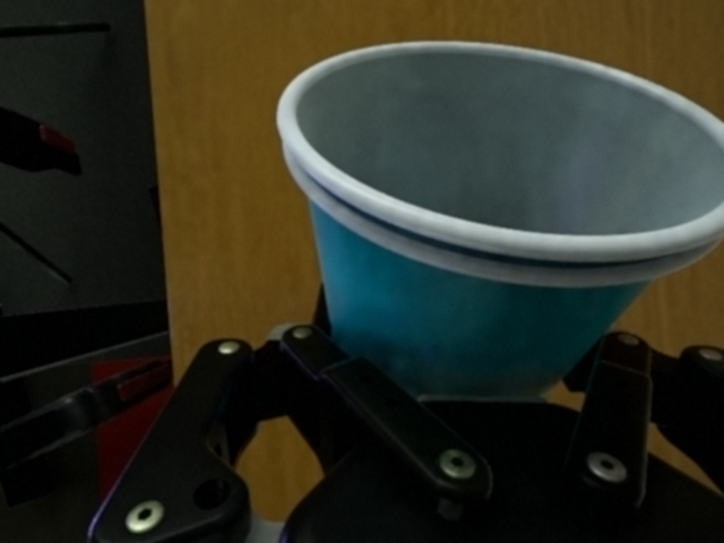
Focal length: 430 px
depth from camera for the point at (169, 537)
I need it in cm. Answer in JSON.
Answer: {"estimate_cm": 6.5}
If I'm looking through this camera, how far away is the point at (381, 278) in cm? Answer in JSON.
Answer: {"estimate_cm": 8.4}
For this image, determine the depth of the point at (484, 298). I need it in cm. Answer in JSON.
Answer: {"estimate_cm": 7.5}
